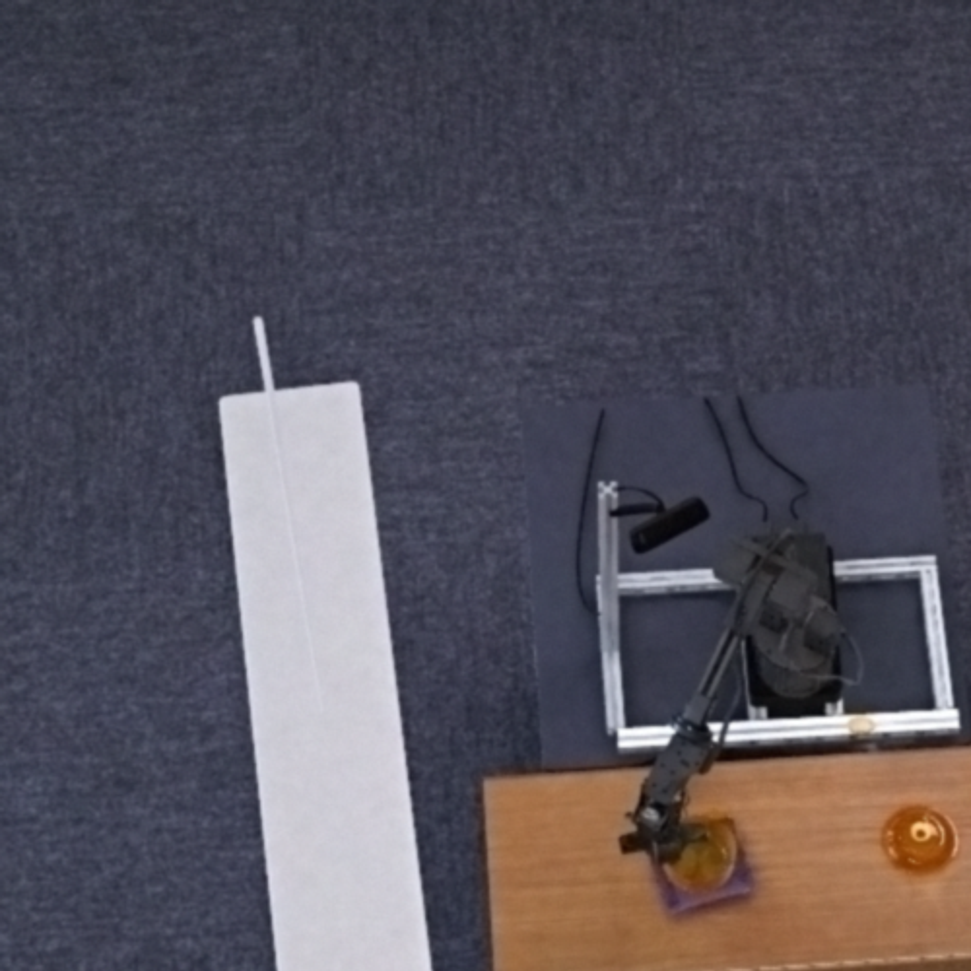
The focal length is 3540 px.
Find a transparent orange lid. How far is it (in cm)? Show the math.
Pixel: (927, 839)
Opposite edges: (881, 839), (958, 839)
Span in pixels = 958 - 881 = 77 px
Real span ≈ 8.9 cm
Distance from the camera = focal length · real span / span in pixels = 3540 · 8.9 / 77 = 409.2 cm
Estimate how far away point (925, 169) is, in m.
5.376
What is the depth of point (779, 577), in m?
3.782
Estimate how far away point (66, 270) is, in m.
5.251
